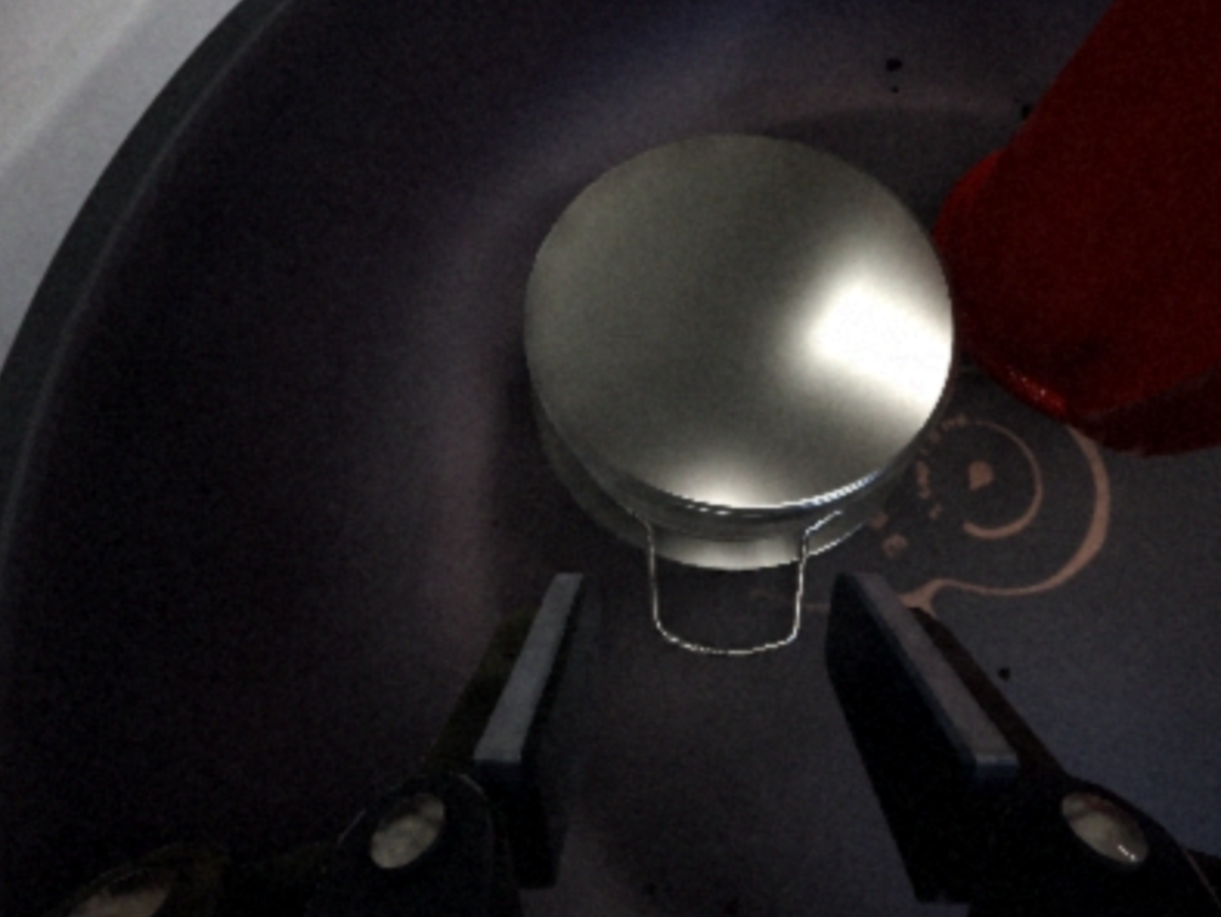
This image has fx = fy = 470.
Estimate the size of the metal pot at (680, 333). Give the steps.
Actual size ≈ 9.3 cm
Edges: (607, 530), (854, 167)
Apparent size = √((854 - 607)² + (530 - 167)²) = 439 px
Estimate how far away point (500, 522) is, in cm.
10.8
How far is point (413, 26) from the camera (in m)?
0.09
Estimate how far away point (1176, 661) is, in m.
0.10
